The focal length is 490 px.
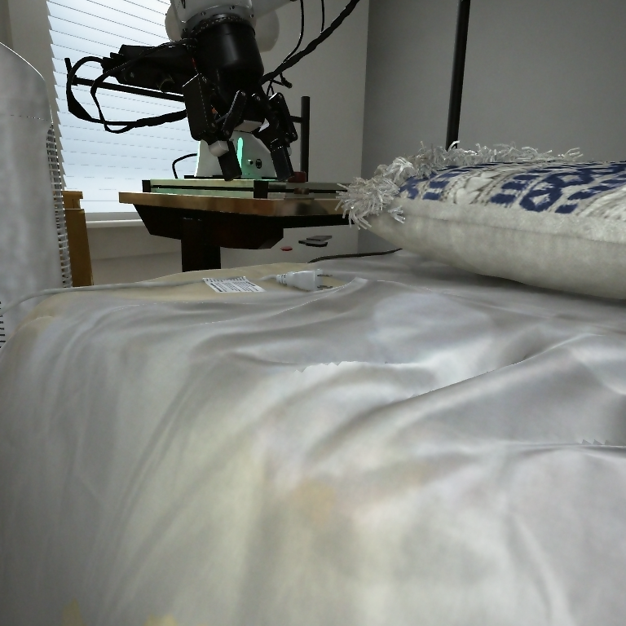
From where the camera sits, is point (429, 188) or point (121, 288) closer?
point (121, 288)

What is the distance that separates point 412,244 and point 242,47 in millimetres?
297

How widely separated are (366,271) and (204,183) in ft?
1.92

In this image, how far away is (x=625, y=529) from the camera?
165mm

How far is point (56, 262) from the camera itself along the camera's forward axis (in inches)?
31.18

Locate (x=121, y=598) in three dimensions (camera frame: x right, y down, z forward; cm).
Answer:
(-8.8, 13.1, 22.3)

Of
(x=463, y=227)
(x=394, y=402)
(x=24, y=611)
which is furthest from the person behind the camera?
(x=463, y=227)

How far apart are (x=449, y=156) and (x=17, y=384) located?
549mm

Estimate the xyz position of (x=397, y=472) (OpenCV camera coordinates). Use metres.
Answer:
(0.035, 0.065, 0.199)

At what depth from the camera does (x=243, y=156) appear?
44.39 inches

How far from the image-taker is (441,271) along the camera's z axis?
2.393 ft

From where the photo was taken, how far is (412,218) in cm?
59.6

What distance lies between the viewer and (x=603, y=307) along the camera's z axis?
16.81 inches

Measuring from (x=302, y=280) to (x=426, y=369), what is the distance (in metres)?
0.28

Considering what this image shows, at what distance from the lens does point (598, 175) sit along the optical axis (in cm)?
46.1

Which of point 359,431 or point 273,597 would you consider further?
point 359,431

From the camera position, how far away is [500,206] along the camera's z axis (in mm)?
496
